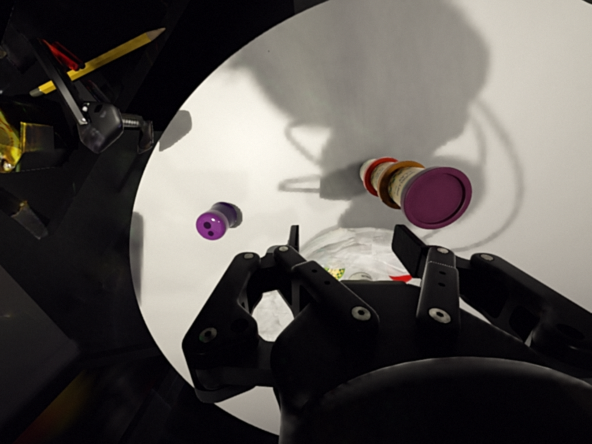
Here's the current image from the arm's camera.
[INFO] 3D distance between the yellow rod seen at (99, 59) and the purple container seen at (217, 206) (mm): 204
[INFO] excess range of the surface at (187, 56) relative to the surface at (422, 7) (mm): 196
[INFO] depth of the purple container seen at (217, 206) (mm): 334
